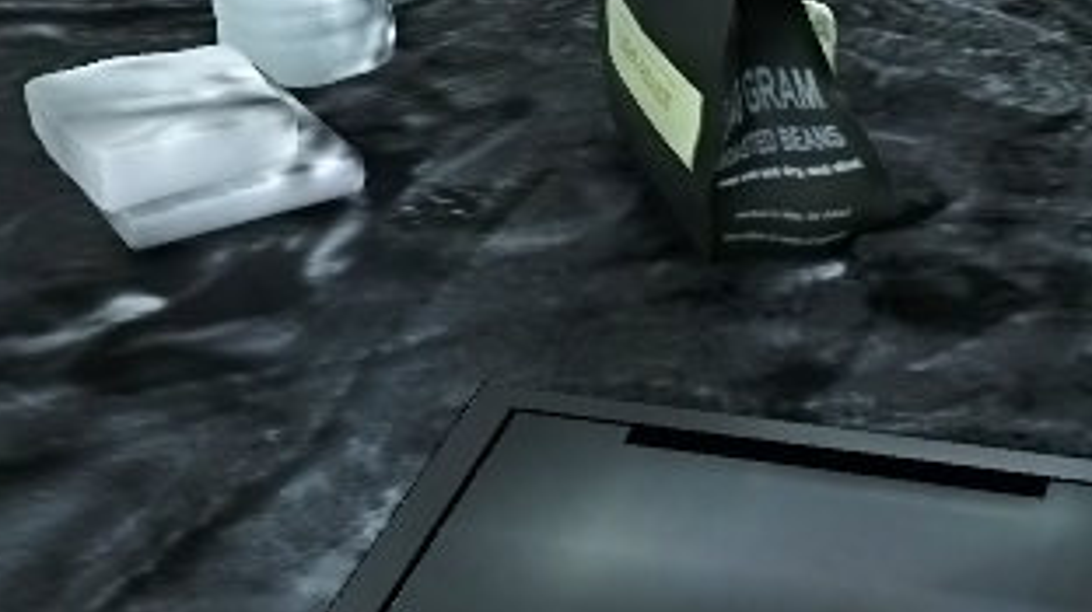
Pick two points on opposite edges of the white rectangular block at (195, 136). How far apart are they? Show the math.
Actual size ≈ 8.5 cm
Opposite edges: (63, 169), (307, 109)
Apparent size = sqrt((307 - 63)^2 + (169 - 109)^2) = 251 px
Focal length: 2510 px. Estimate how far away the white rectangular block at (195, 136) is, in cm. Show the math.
Distance = focal length * actual size / apparent size = 2510 * 8.5 / 251 = 85.0 cm
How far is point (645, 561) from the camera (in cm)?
66.3
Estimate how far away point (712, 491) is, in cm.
68.9
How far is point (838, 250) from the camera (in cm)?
80.5
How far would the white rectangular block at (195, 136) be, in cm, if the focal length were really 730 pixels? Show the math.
Distance = focal length * actual size / apparent size = 730 * 8.5 / 251 = 24.7 cm
